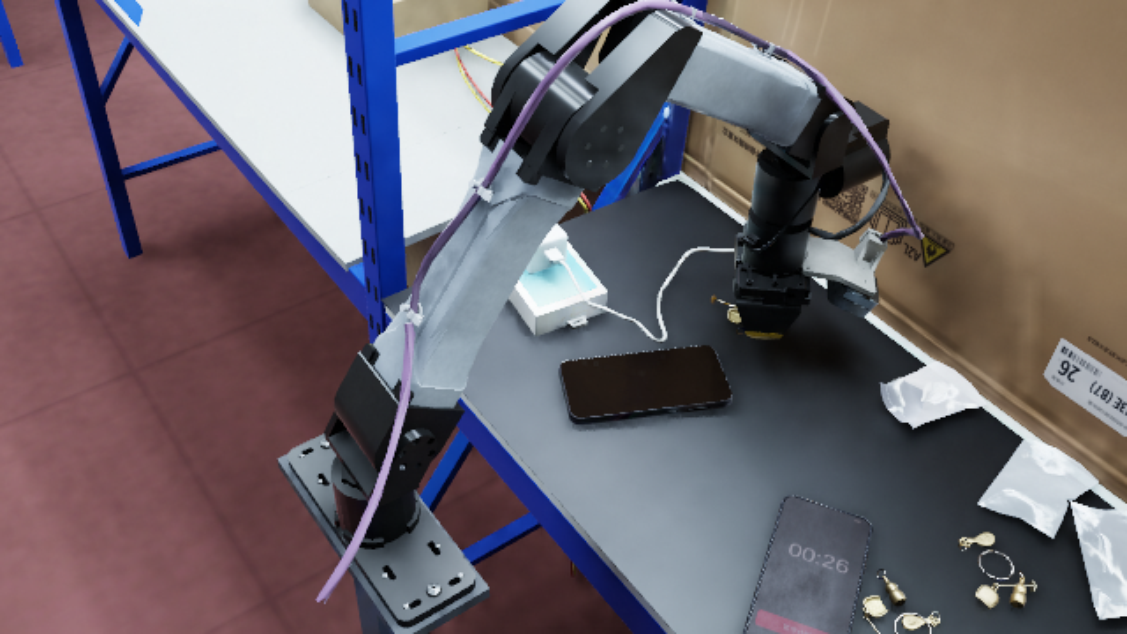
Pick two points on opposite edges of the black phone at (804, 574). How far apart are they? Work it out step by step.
Actual size ≈ 7.7 cm
Opposite edges: (764, 562), (860, 591)
Apparent size = √((860 − 764)² + (591 − 562)²) = 100 px
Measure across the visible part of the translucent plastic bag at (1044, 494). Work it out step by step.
Actual size ≈ 6.2 cm
Opposite edges: (1005, 466), (1066, 510)
Apparent size = √((1066 − 1005)² + (510 − 466)²) = 75 px
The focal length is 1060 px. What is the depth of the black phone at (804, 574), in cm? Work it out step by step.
Distance from the camera = focal length × actual size ÷ apparent size = 1060 × 7.7 ÷ 100 = 81.6 cm
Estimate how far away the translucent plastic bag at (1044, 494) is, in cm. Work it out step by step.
Distance from the camera = focal length × actual size ÷ apparent size = 1060 × 6.2 ÷ 75 = 87.6 cm
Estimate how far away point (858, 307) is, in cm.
97.1
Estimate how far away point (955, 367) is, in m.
1.02
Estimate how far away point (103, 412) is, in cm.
193.3
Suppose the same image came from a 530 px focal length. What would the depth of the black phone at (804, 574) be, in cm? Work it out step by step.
Distance from the camera = focal length × actual size ÷ apparent size = 530 × 7.7 ÷ 100 = 40.8 cm
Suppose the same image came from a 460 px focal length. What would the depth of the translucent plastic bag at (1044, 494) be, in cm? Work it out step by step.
Distance from the camera = focal length × actual size ÷ apparent size = 460 × 6.2 ÷ 75 = 38.0 cm
